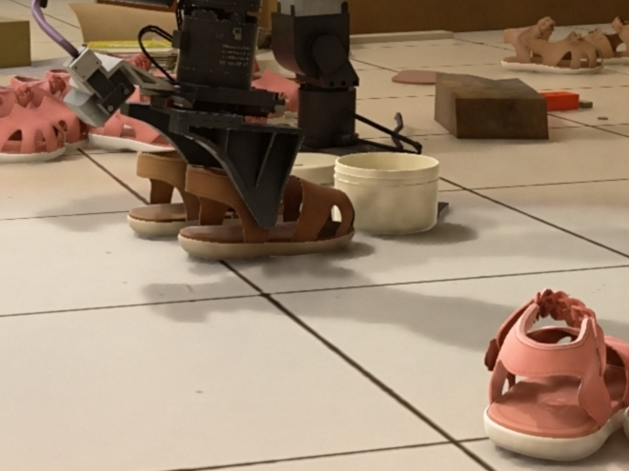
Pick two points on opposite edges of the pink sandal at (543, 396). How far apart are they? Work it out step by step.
Real span ≈ 8.0 cm
Edge pixels: (501, 447), (602, 328)
Span in pixels = √((602 − 501)² + (447 − 328)²) = 156 px
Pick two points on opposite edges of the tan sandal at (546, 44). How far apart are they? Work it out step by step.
Real span ≈ 14.0 cm
Edge pixels: (503, 42), (599, 48)
Span in pixels = √((599 − 503)² + (48 − 42)²) = 96 px
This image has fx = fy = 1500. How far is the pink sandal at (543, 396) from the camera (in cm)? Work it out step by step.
Depth = focal length × real span / span in pixels = 1500 × 8.0 / 156 = 76.9 cm
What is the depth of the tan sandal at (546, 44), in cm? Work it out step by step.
Depth = focal length × real span / span in pixels = 1500 × 14.0 / 96 = 218.8 cm
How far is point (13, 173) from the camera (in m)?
1.518
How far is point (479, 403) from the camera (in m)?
0.832
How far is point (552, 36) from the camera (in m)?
2.779
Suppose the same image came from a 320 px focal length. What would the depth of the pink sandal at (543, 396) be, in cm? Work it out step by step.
Depth = focal length × real span / span in pixels = 320 × 8.0 / 156 = 16.4 cm
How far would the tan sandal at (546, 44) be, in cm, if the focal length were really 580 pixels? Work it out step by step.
Depth = focal length × real span / span in pixels = 580 × 14.0 / 96 = 84.6 cm
